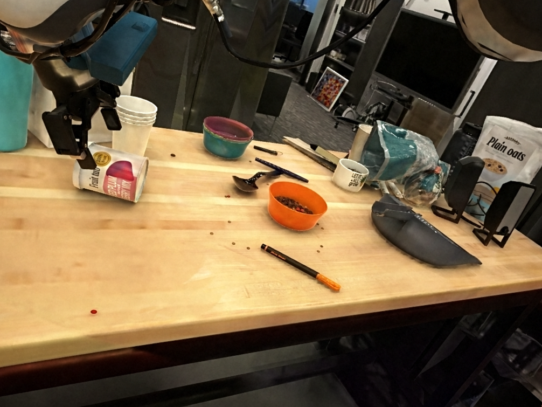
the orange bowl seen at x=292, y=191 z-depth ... 0.80 m
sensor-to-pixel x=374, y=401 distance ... 1.55 m
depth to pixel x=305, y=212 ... 0.78 m
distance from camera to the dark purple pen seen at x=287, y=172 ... 0.93 m
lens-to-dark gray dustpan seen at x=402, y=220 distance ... 0.78 m
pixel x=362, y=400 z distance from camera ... 1.54 m
